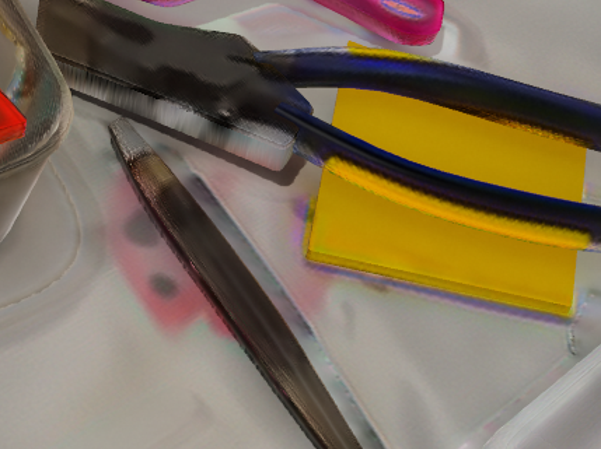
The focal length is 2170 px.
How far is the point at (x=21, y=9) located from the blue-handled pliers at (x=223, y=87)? Around 6.6 centimetres.
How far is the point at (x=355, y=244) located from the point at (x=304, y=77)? Around 6.0 centimetres.
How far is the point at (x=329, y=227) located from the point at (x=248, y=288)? Around 4.2 centimetres.
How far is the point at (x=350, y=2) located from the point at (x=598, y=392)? Around 15.8 centimetres.
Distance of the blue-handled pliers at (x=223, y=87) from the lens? Around 61.0 centimetres.
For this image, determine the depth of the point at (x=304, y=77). Around 62.5 centimetres.
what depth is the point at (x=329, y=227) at Around 59.5 centimetres.
